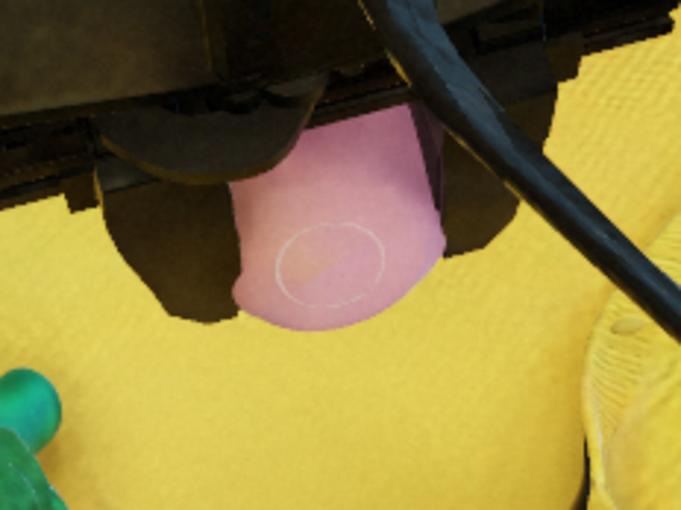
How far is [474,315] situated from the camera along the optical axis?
348 millimetres

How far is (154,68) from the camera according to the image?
23.0 centimetres

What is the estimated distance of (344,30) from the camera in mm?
225

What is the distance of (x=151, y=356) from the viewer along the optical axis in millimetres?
344

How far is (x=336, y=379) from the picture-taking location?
34.2 cm

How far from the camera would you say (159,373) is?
0.343 meters

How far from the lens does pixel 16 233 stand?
354 millimetres

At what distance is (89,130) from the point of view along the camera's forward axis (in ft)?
0.793

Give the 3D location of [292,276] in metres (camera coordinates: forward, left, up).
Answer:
(0.271, 0.007, -0.003)

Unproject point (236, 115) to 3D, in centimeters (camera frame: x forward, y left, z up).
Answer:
(23.6, 1.3, 1.7)

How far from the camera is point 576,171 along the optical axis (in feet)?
1.182

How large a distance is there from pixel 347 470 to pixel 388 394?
0.63 inches

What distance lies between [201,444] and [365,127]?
0.299 ft

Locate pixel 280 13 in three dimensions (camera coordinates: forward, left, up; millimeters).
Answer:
(218, 7, 28)

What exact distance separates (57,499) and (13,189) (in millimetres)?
68
